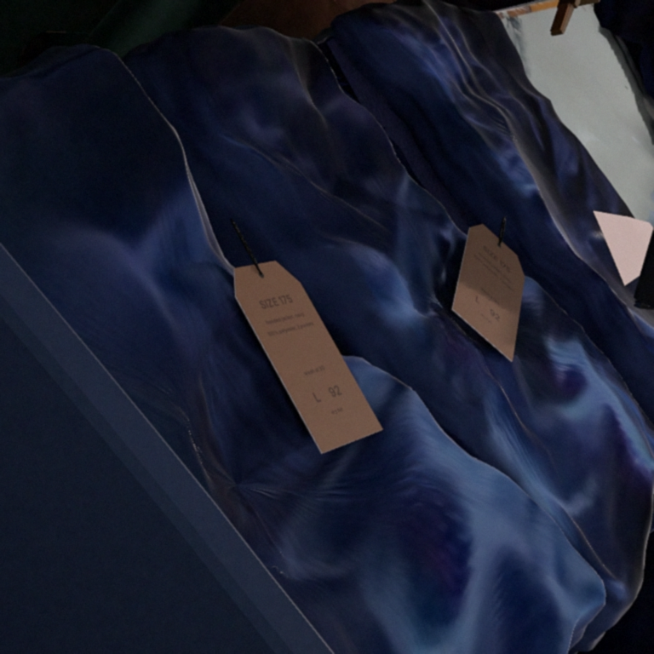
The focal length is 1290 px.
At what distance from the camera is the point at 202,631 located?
412mm

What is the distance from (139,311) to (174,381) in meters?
0.042

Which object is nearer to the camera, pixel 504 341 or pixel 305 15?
pixel 504 341

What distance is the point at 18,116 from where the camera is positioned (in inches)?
27.04

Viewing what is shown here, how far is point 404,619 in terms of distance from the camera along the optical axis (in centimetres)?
69.0

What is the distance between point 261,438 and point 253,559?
27.9 centimetres

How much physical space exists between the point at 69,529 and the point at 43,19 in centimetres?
175.3

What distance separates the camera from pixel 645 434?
1.006m

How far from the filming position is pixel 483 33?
126.1 centimetres

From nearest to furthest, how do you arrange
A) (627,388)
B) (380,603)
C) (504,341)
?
(380,603) < (504,341) < (627,388)

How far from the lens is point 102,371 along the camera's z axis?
409mm

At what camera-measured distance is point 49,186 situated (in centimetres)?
68.2

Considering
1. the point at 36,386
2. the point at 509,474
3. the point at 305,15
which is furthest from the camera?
the point at 305,15

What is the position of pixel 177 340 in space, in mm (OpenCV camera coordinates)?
(-79, 7, 683)

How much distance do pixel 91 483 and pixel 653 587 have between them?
831 millimetres

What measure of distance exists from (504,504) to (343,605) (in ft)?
0.560

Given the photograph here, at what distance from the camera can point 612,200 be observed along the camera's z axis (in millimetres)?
1251

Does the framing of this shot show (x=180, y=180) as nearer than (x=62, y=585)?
No

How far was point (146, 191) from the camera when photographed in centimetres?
72.8

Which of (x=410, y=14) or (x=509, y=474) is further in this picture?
(x=410, y=14)

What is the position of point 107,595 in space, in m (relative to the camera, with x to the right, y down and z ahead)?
(-0.072, 0.088, 0.422)

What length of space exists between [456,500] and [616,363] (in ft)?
1.125

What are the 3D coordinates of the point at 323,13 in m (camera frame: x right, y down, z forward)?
(-0.006, -0.504, 2.073)
